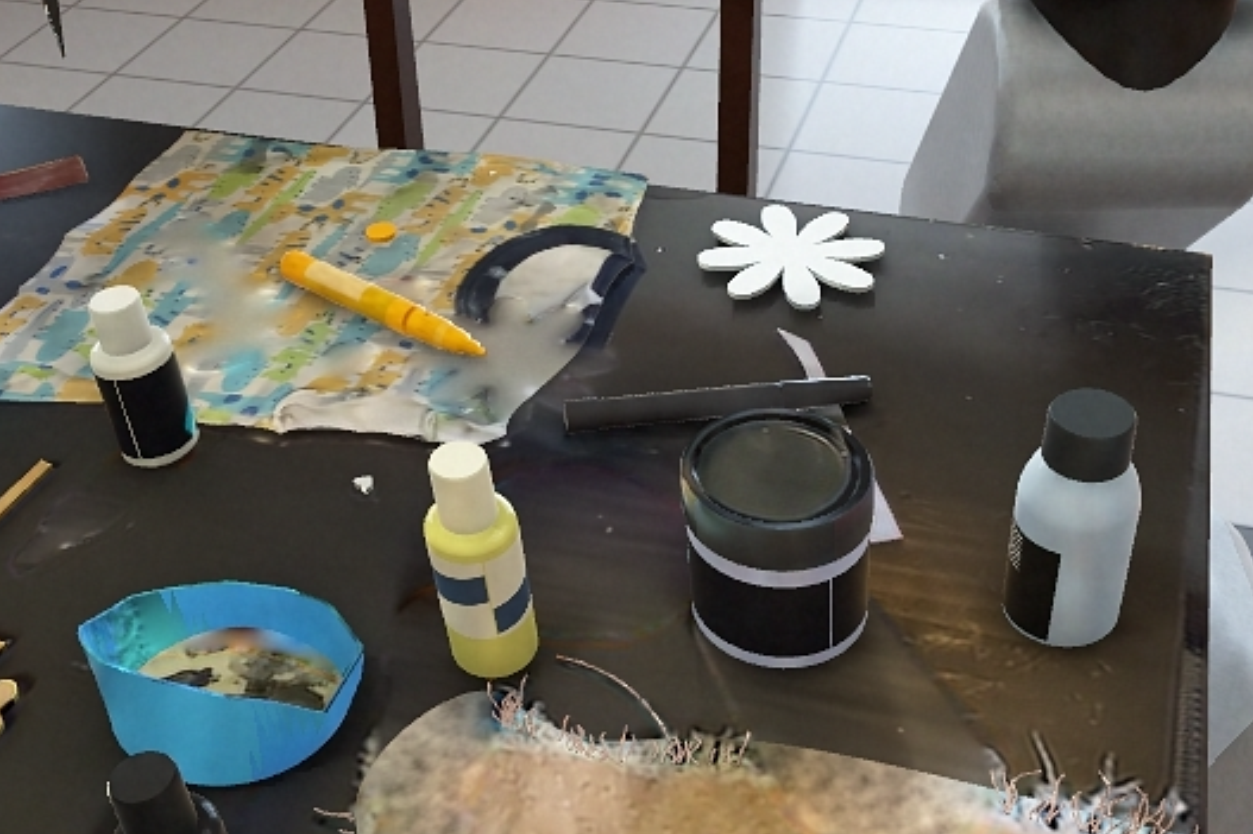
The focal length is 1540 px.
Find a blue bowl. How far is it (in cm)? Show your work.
Pixel: (174, 690)
Opposite edges: (104, 700), (361, 663)
Size in pixels = sqrt((361 - 104)**2 + (700 - 663)**2) = 260 px
Actual size ~ 9.3 cm
Distance from the camera = focal length * actual size / size in pixels = 1540 * 9.3 / 260 = 55.1 cm
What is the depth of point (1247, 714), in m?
1.246
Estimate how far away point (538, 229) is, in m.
0.846
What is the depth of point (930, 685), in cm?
58.9
